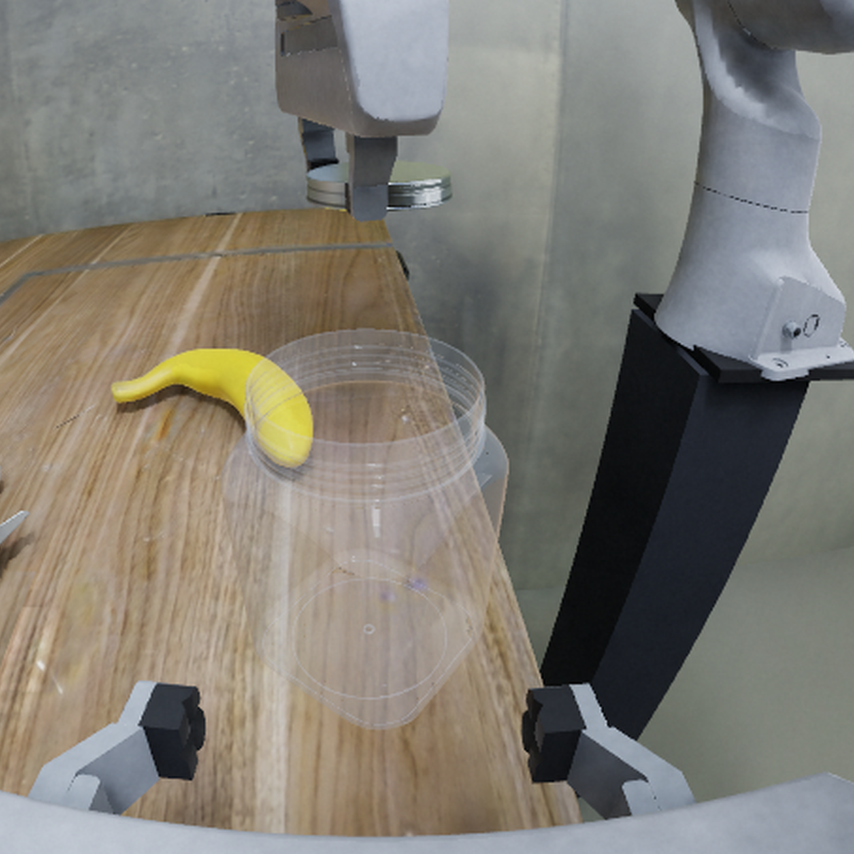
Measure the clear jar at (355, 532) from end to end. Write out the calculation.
Actual size ≈ 14.7 cm
Edge pixels: (328, 707), (387, 330)
Size in pixels = √((387 - 328)² + (707 - 330)²) = 382 px
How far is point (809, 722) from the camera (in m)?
1.03
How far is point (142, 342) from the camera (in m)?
0.53
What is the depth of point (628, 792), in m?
0.10
